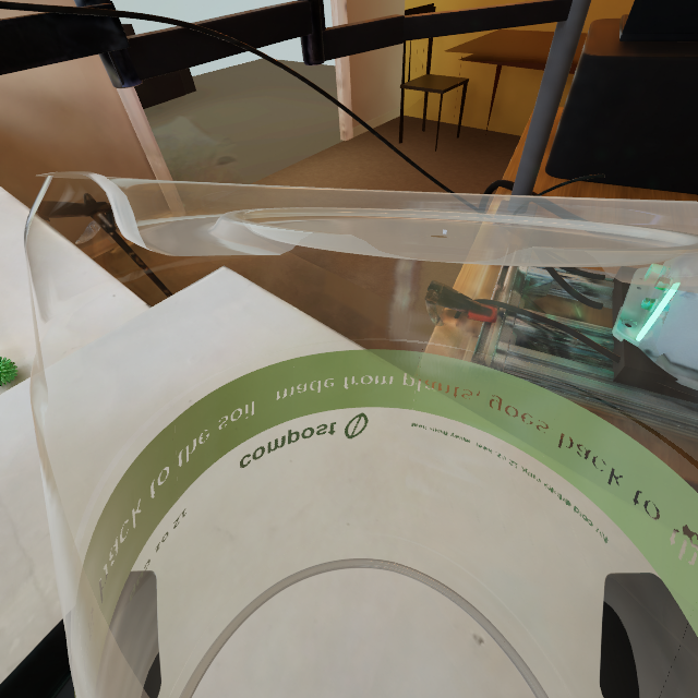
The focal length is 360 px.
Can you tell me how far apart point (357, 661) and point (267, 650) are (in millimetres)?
32

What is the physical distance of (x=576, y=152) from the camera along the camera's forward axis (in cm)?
78.9

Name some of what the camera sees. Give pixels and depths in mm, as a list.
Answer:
- clear cup [337, 482]: 89 mm

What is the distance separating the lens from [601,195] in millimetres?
776

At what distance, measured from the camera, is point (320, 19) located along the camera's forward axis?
15.87 inches

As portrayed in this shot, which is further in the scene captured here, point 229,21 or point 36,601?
point 229,21

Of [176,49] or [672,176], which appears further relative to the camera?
[672,176]

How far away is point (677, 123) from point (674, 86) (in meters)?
0.067

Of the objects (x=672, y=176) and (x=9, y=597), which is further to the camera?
(x=672, y=176)

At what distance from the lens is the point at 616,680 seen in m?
0.054

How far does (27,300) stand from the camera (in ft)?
2.089

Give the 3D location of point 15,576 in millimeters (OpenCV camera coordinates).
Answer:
(-138, 94, 151)

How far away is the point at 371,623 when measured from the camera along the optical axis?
0.133 m

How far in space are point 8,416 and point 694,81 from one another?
3.445 feet

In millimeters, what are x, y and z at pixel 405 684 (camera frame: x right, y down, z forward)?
(19, 112, 121)

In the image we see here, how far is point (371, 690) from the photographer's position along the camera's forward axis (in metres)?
0.121

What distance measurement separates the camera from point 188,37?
12.74 inches

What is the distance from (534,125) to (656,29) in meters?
0.396
